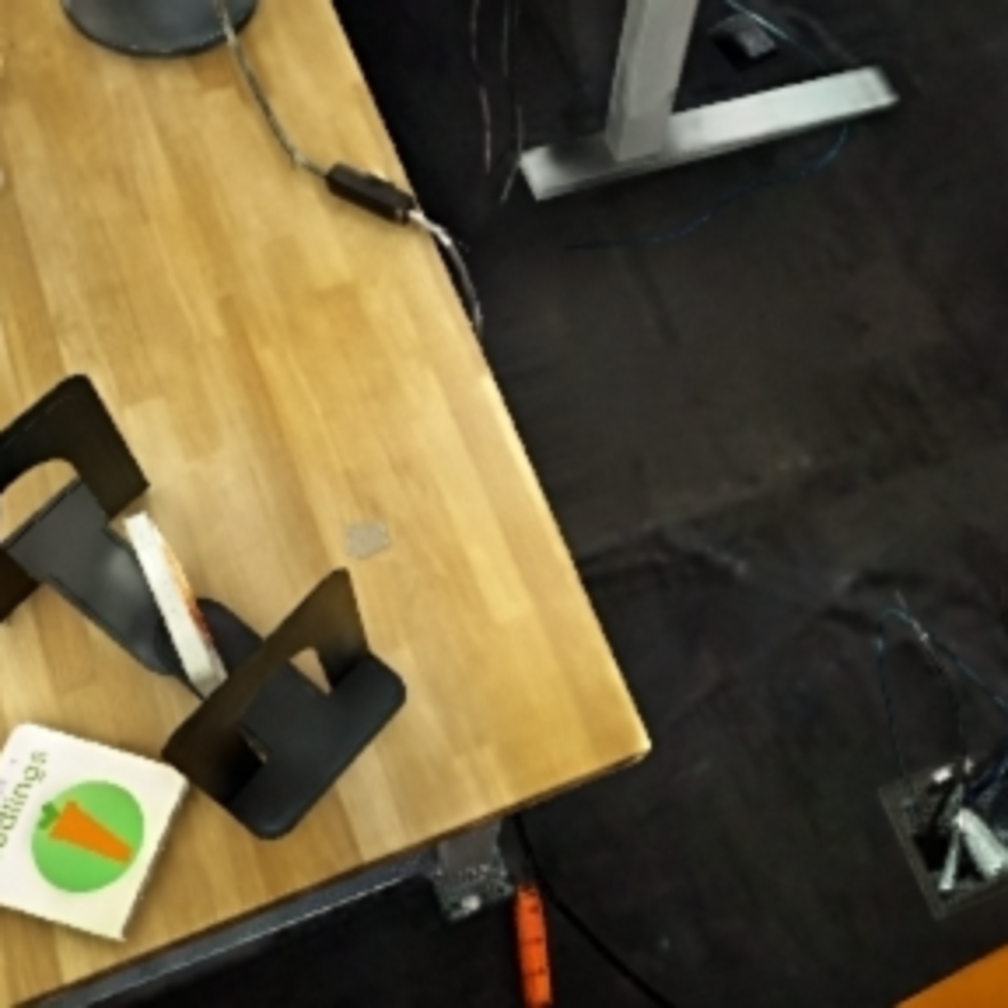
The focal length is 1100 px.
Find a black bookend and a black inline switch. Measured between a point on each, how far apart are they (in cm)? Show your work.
Black bookend: pixel (327, 729), depth ≈ 63.9 cm
Black inline switch: pixel (365, 183), depth ≈ 77.7 cm
Gap in the image plane ≈ 35.8 cm
Depth gap = 77.7 − 63.9 = 13.8 cm
Straight-line distance = √(gap in the image plane² + depth gap²) = √(35.8² + 13.8²) = 38.4 cm
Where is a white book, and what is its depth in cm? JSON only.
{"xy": [36, 803], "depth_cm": 59.7}
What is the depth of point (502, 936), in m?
1.295
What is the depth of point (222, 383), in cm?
72.6
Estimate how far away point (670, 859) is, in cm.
135.0
